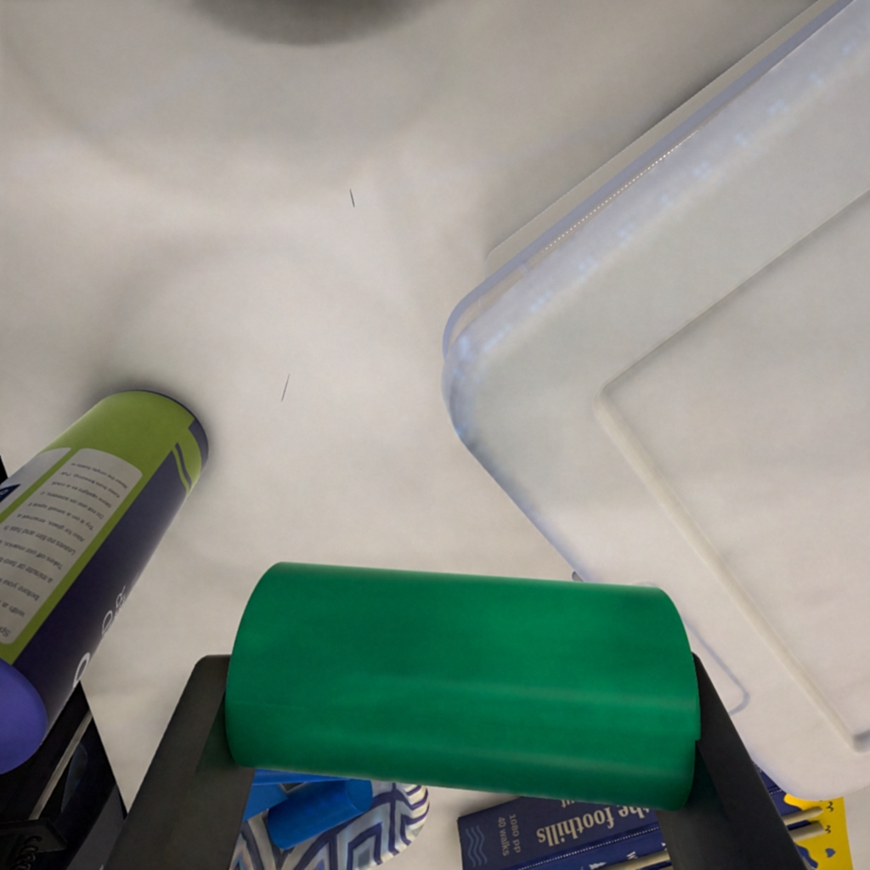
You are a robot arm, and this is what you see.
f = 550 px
Q1. Find: distance between gripper tips and the blue cylinder at (306, 811).
1) 0.316m
2) 0.195m
3) 0.511m
A1. 1)

